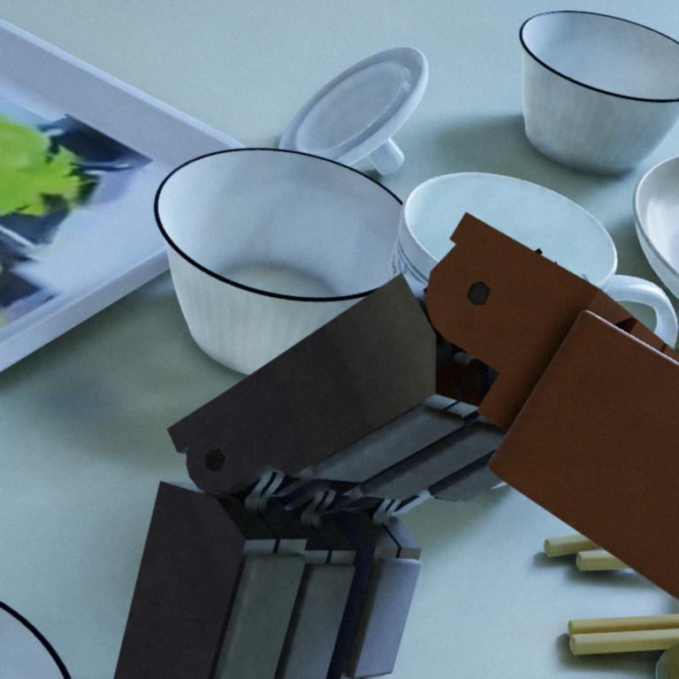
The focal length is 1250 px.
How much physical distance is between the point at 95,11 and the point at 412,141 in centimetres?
21.8

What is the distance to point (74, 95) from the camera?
0.664m

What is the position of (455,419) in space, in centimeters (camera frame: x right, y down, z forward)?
(2.5, 1.7, 27.1)

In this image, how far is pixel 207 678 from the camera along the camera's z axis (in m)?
0.262

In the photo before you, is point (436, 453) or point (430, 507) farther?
point (430, 507)

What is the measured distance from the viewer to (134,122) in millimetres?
651

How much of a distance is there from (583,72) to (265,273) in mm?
299

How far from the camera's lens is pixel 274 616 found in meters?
0.279

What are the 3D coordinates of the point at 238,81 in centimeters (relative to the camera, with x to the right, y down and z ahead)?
(-5.9, -15.0, 73.0)

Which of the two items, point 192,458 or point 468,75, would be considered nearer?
point 192,458

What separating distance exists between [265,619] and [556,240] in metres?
0.259

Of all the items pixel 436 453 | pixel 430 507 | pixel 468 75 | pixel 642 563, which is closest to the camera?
pixel 642 563

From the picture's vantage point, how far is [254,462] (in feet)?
0.869

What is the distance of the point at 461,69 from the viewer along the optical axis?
79.8 cm

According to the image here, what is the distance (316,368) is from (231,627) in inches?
2.27

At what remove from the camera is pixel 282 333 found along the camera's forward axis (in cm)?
49.7

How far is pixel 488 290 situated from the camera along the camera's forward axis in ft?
0.820
